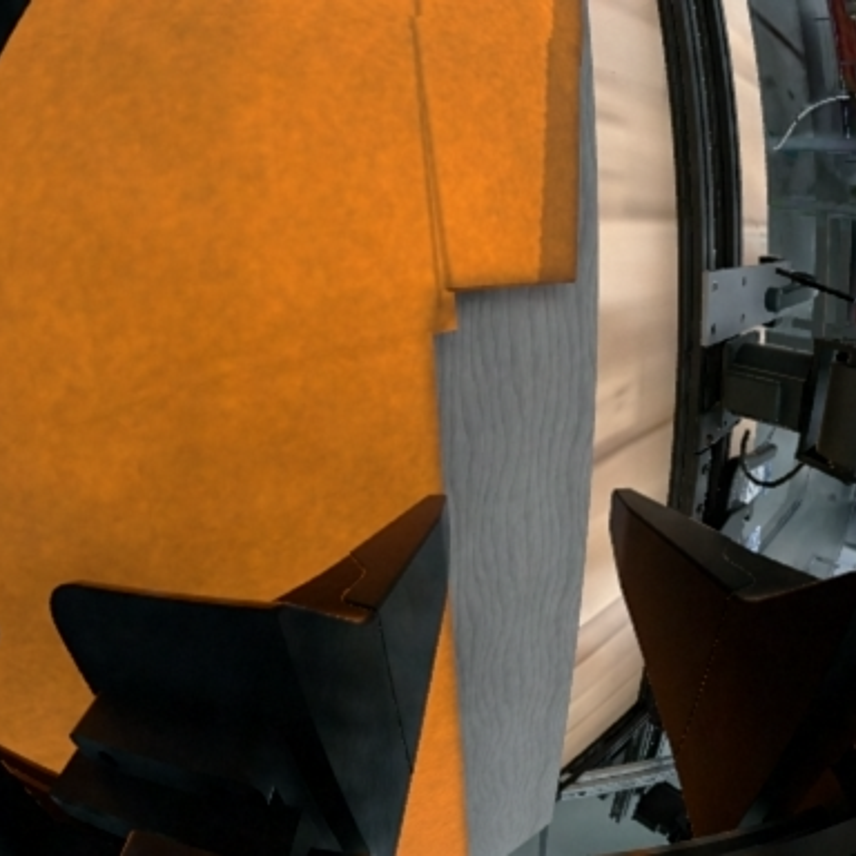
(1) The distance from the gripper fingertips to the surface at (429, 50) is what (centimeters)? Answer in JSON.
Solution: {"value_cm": 11.0}
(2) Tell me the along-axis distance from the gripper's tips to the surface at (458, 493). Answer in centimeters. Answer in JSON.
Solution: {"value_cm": 3.1}
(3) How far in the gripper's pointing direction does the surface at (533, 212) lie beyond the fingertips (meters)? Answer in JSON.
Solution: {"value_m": 0.044}
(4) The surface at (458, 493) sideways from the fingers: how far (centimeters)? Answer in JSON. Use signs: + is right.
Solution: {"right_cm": -1.7}
